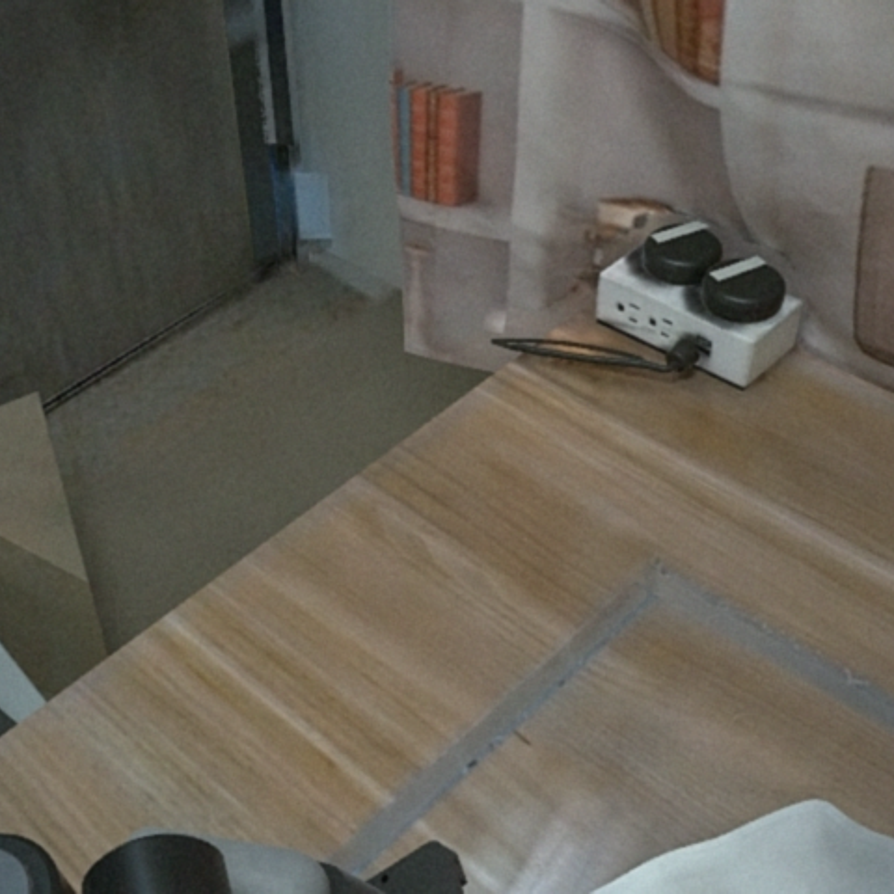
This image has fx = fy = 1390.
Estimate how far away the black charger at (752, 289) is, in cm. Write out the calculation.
Real size ≈ 6.0 cm
Edges: (702, 296), (785, 285)
Size in the image = √((785 − 702)² + (296 − 285)²) = 84 px
Distance from the camera = focal length × real size / size in the image = 1390 × 6.0 / 84 = 99.3 cm
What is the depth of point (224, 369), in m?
2.501
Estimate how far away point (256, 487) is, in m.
2.270
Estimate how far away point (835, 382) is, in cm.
104.8
